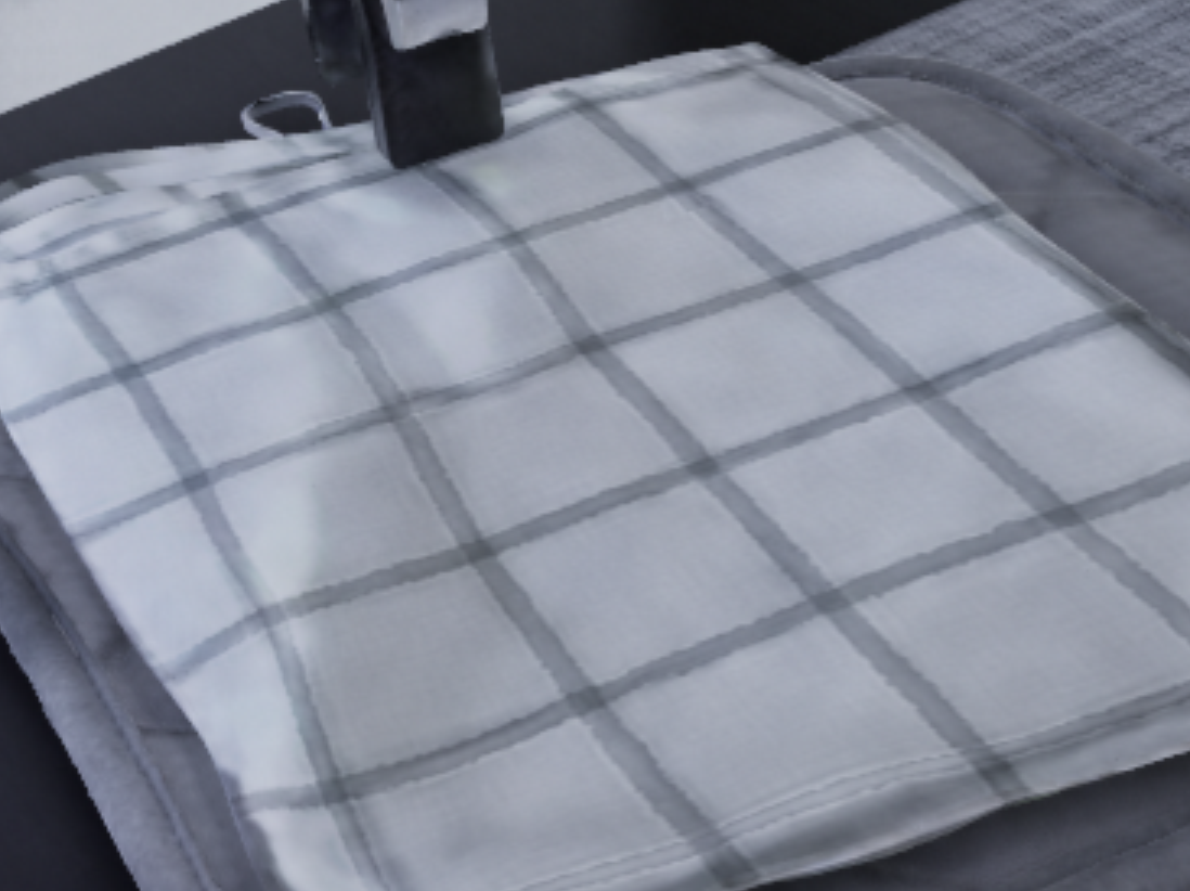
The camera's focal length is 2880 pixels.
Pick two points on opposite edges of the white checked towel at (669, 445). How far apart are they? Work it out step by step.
True size ≈ 15.9 cm
Opposite edges: (123, 629), (1120, 295)
Apparent size = √((1120 - 123)² + (629 - 295)²) = 1051 px
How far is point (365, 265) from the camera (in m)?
0.487
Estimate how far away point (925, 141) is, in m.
0.493
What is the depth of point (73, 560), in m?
0.435
